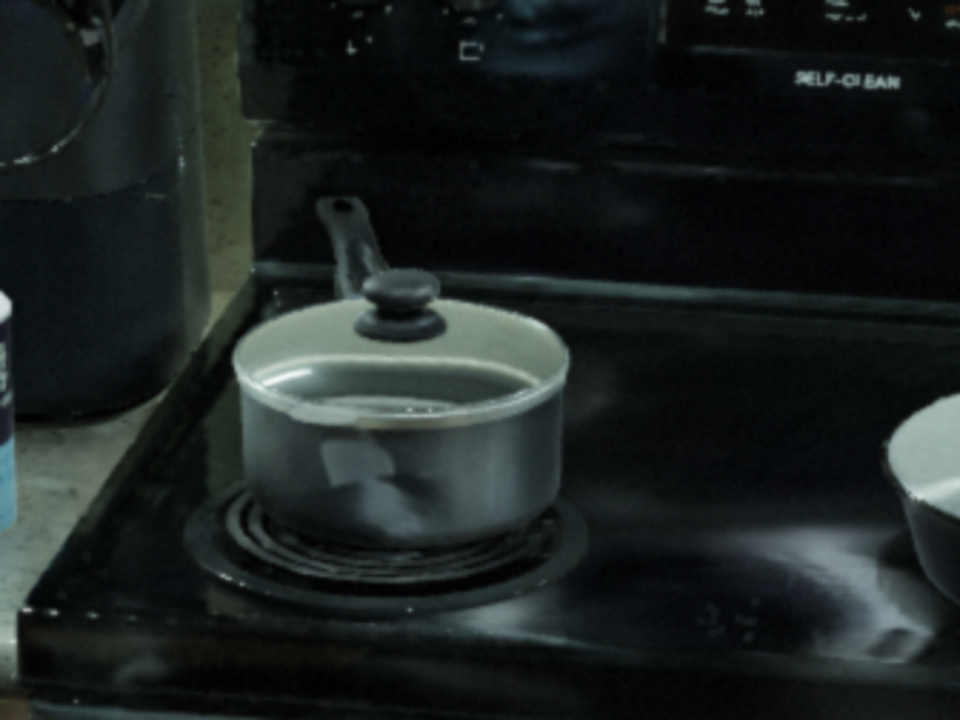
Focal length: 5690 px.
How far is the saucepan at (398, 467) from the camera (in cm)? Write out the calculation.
Real span ≈ 17.8 cm
Endpoints: (246, 467), (560, 467)
Span in pixels = 560 - 246 = 314 px
Distance = focal length · real span / span in pixels = 5690 · 17.8 / 314 = 322.6 cm
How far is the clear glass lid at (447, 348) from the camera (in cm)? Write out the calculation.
Real span ≈ 18.8 cm
Endpoints: (237, 348), (565, 348)
Span in pixels = 565 - 237 = 328 px
Distance = focal length · real span / span in pixels = 5690 · 18.8 / 328 = 326.1 cm
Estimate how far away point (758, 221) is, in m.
3.57
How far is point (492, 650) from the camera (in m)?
3.08
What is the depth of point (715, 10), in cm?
351.9
